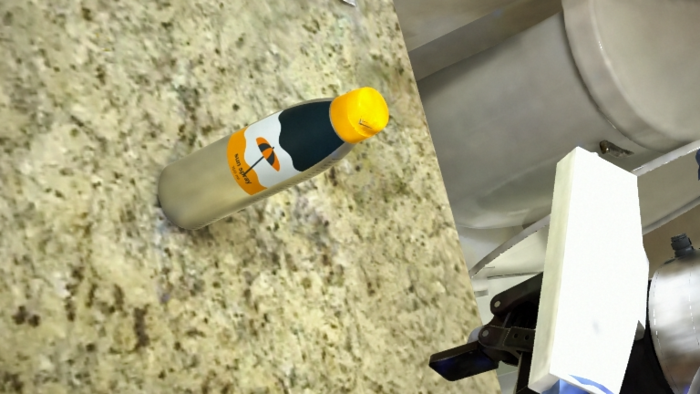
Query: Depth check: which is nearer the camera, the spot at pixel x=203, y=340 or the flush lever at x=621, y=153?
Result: the spot at pixel x=203, y=340
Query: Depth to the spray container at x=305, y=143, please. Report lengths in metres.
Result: 1.073 m
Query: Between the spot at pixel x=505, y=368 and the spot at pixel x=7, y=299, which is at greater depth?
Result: the spot at pixel x=505, y=368
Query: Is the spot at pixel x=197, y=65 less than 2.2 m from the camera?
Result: yes
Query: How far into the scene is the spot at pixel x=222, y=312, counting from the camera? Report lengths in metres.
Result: 1.176 m
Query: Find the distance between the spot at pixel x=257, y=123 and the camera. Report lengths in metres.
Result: 1.107 m
